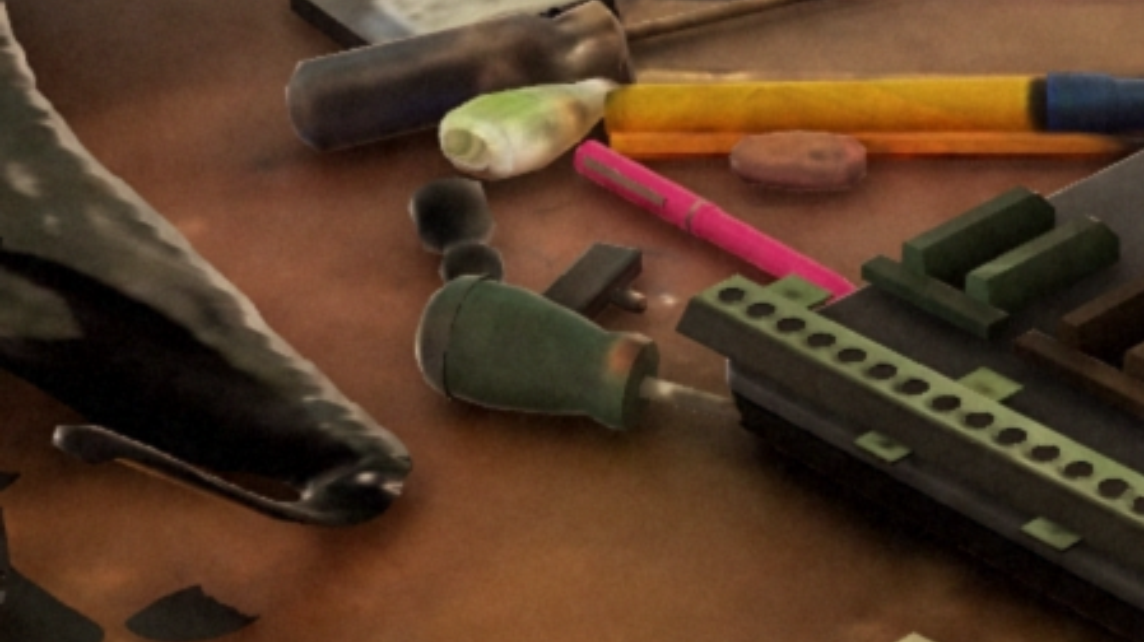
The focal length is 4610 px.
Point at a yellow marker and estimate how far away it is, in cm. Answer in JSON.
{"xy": [905, 103], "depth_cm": 134.6}
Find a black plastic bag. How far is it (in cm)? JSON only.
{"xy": [115, 273], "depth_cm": 121.4}
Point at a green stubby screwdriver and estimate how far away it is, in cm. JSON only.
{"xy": [462, 352], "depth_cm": 120.4}
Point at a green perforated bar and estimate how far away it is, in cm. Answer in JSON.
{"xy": [1132, 515], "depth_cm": 111.1}
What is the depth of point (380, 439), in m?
1.186
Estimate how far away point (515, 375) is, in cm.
120.2
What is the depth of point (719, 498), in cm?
118.1
